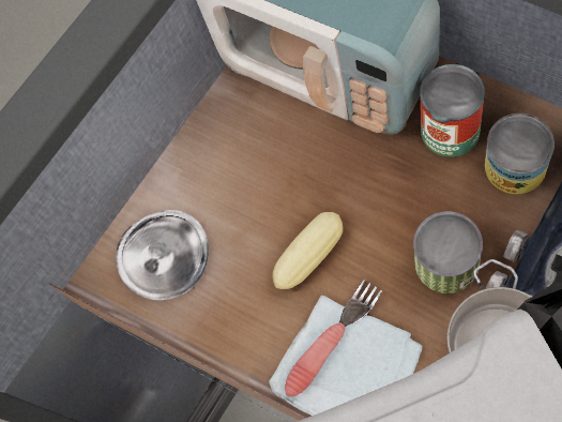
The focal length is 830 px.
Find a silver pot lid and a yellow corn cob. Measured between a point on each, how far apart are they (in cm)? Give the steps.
Silver pot lid: at (173, 256), depth ≈ 82.3 cm
Yellow corn cob: at (289, 270), depth ≈ 79.3 cm
Offset in the image plane ≈ 11.8 cm
Depth offset = 82.3 - 79.3 = 3.0 cm
Distance = √(offset in the image plane² + depth offset²) = √(11.8² + 3.0²) = 12.2 cm
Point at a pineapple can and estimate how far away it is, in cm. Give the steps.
Pixel: (522, 183)
Edge pixels: (484, 167), (543, 179)
Size in the image = √((543 - 484)² + (179 - 167)²) = 60 px
Actual size ≈ 5.9 cm
Depth = focal length · actual size / size in the image = 830 · 5.9 / 60 = 81.6 cm
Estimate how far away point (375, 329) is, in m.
0.788
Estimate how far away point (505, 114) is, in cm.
87.3
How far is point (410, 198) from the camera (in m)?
0.843
